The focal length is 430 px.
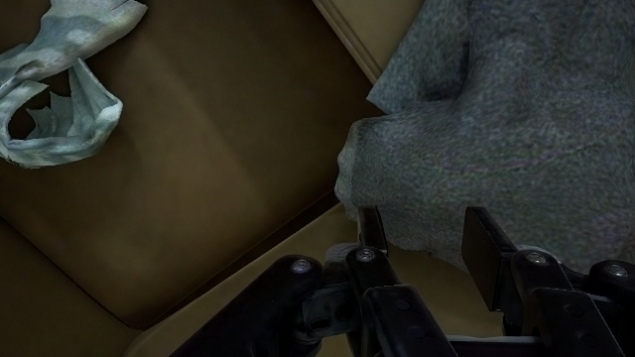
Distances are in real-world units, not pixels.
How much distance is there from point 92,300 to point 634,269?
76.5 cm

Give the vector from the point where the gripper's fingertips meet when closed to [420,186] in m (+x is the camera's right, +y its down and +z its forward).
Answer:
(0.027, -0.014, 0.110)

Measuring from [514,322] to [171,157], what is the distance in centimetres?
52.8

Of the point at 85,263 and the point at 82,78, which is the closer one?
the point at 82,78

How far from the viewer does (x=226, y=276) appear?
831 millimetres

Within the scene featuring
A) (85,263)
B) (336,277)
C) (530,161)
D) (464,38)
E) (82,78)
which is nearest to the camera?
(336,277)

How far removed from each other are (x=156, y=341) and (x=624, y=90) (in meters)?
0.56

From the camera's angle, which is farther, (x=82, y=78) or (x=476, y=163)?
(x=82, y=78)

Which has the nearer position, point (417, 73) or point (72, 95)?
point (417, 73)

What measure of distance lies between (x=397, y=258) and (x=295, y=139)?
23.9 centimetres

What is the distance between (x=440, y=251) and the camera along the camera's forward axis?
1.057ft

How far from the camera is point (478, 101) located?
0.26 meters

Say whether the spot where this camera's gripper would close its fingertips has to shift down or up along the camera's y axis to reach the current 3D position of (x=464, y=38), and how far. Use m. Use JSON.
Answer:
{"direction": "up", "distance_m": 0.114}

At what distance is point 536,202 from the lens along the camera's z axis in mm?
258

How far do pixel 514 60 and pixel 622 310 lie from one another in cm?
18.3

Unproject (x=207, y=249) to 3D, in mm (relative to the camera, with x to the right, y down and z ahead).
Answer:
(-165, 107, 651)

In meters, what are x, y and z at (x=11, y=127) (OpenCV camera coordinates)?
(-0.405, -0.068, 0.573)

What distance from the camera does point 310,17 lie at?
0.56m

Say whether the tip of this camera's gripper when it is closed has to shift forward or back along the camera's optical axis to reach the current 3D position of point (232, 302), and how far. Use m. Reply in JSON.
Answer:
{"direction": "back", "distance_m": 0.067}

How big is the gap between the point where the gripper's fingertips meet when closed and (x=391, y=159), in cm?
14.0

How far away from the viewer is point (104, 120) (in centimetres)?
48.8

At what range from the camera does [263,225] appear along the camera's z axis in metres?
0.65

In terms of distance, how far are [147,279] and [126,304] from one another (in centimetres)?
7.7

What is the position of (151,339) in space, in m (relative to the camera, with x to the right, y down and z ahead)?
(-0.224, 0.217, 0.584)

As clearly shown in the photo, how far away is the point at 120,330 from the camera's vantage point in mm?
718

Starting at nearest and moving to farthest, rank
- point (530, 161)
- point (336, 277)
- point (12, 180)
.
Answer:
point (336, 277) < point (530, 161) < point (12, 180)

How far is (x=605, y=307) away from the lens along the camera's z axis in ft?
0.37
